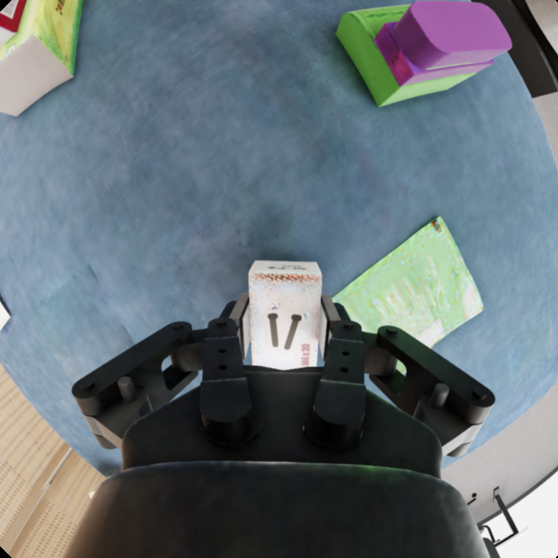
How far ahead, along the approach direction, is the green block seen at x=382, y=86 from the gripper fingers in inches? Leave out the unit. 0.5
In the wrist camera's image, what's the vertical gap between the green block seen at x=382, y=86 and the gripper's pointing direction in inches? up 5.4
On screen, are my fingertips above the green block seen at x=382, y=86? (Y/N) N.
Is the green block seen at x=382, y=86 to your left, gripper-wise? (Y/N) N.
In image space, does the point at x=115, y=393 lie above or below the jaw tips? Below.
